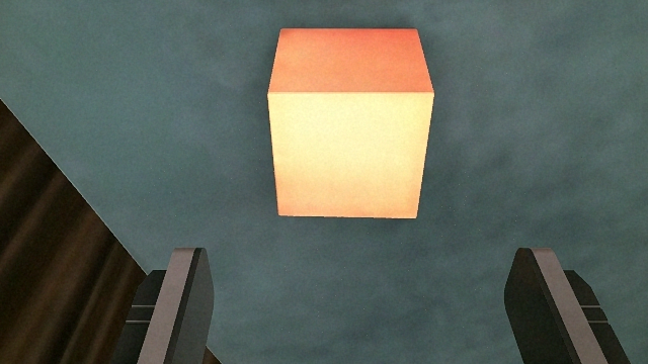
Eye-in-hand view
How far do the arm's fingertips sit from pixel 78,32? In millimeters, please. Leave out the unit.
143

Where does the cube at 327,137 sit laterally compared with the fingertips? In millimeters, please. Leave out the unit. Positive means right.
-8

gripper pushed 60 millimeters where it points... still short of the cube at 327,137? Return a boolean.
false

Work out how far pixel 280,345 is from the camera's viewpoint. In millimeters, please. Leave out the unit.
323

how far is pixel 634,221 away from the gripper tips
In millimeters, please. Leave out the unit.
187

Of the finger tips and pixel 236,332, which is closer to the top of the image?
the finger tips

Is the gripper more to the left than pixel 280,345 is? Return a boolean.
false

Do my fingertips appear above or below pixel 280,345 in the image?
above

